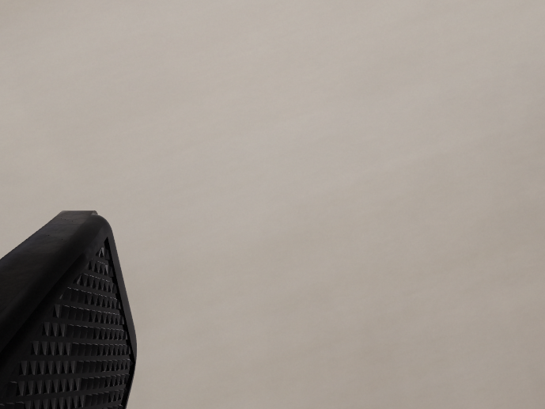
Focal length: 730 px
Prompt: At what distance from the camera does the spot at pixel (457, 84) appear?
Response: Its depth is about 224 mm.

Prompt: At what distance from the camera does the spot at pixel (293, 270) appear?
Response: Its depth is about 222 mm.

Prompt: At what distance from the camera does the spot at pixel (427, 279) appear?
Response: Its depth is about 218 mm.

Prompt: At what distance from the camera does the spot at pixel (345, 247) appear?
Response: Its depth is about 221 mm.

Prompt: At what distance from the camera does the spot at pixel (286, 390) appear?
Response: Its depth is about 218 mm.

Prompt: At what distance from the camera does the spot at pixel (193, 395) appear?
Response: Its depth is about 221 mm.

